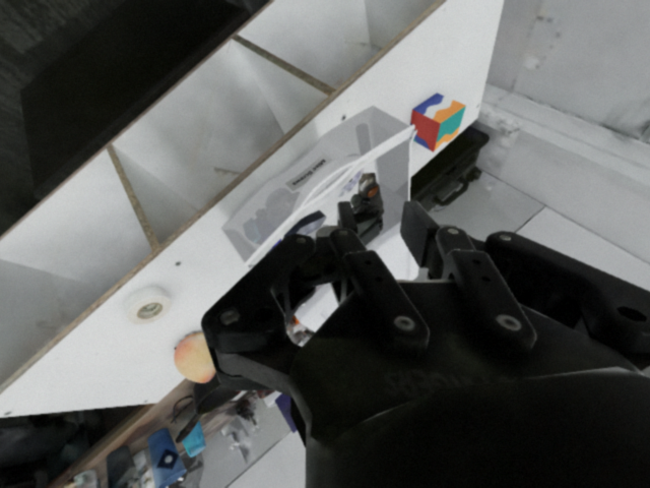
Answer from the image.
Checking the cube located at (430,124) against the dark grey container located at (123,458), the one with less depth is the cube.
From the masking tape roll located at (137,305) to the cube located at (430,124) it is 49.6cm.
Between the surface at (8,113) and the dark grey container located at (123,458), the distance is 101.3cm.
From the camera's viewpoint, the farther of the masking tape roll located at (137,305) and the surface at (8,113) is the surface at (8,113).
